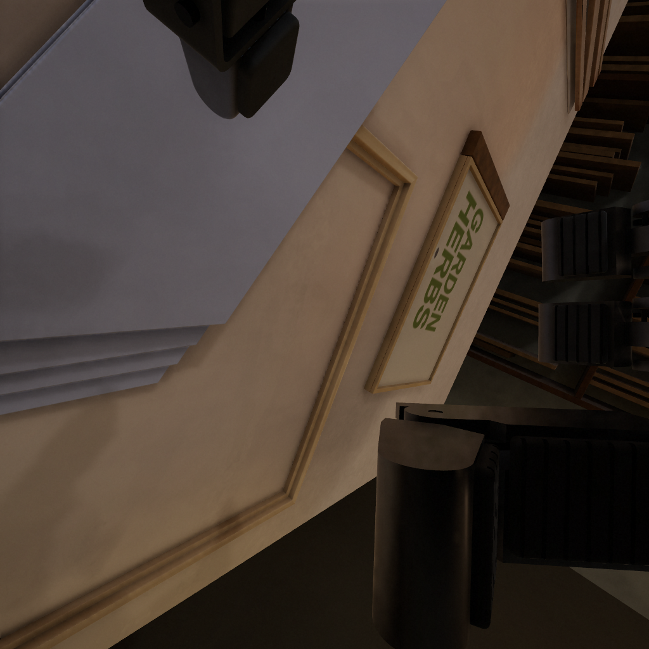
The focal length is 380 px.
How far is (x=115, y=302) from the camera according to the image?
0.594ft

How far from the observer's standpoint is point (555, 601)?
1.465m

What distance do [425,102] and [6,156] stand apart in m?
0.360

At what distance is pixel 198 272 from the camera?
0.209 meters

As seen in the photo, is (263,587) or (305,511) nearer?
(305,511)

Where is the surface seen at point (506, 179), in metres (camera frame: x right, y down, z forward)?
(0.318, -0.254, 0.658)

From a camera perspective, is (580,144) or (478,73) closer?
(478,73)

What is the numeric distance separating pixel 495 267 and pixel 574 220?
0.783 metres

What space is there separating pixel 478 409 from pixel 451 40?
418 millimetres

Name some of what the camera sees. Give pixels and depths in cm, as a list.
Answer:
- thin wood strip [579,79]: 69.8 cm

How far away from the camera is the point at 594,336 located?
0.130 metres

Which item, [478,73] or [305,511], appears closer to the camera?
[478,73]

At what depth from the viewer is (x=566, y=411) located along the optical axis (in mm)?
82

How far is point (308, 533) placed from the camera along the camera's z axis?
4.383ft

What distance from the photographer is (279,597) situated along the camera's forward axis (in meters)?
1.060

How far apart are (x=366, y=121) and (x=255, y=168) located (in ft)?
0.514

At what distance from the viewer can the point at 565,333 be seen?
13.6cm

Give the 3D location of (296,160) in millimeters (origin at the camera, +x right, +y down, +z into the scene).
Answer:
(-17, -98, 226)
